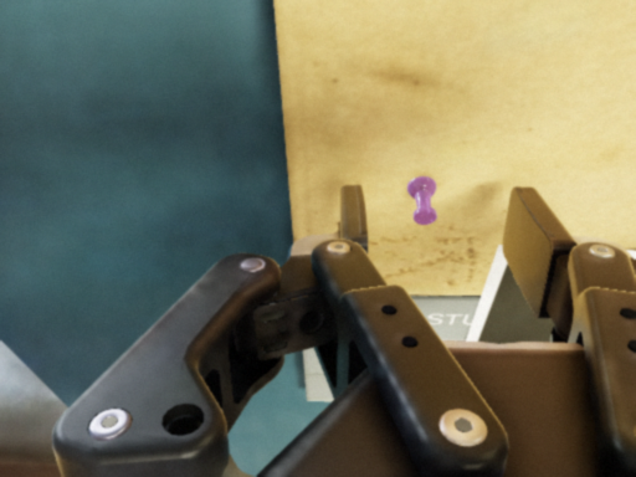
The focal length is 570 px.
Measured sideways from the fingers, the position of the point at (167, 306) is 10.8 centimetres left.
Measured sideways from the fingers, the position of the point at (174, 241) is 9.3 centimetres left.
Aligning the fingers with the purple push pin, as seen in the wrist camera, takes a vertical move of 0.6 centimetres up.
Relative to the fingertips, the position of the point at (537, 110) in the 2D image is higher.
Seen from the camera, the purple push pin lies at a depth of 17.3 centimetres.
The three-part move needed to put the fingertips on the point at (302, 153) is 3.9 centimetres left, 1.7 centimetres up and 0.6 centimetres forward.
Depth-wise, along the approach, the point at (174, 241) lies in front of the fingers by 4.5 centimetres.
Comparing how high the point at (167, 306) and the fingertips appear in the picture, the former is lower.
